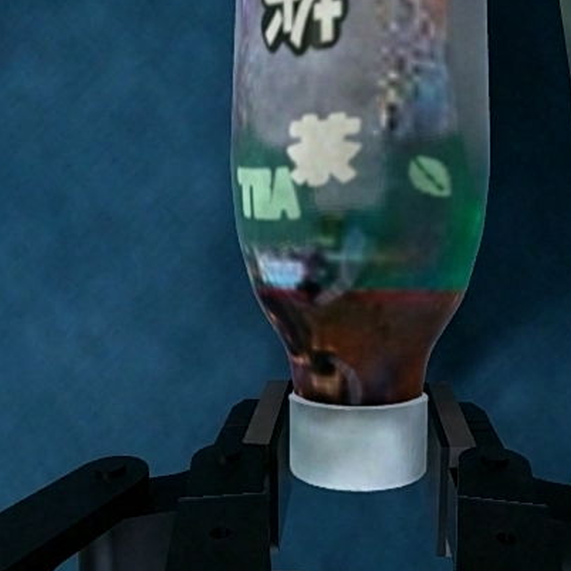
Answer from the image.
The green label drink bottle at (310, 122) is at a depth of 12 cm.
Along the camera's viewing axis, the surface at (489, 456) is 11 cm out.
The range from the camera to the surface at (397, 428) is 13 cm.
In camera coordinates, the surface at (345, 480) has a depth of 13 cm.
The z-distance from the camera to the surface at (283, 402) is 14 cm.
